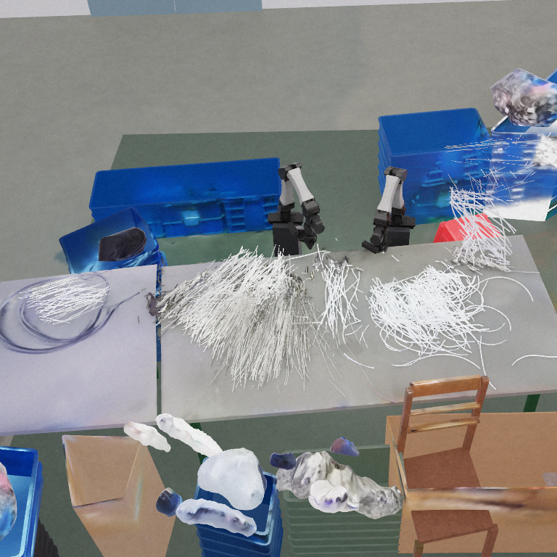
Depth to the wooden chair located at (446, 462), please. The wooden chair located at (446, 462) appears at a camera distance of 3.38 m.
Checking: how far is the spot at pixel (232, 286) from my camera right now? From the viewpoint of this photo, the spot at pixel (232, 286) is 3.68 m away.
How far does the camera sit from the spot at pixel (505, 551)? The distance from the camera to the spot at pixel (505, 551) comes out to 3.52 m.
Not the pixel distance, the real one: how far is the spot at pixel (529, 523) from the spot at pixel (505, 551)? The distance separating the spot at pixel (529, 523) and the spot at pixel (505, 551) is roughly 0.32 m.
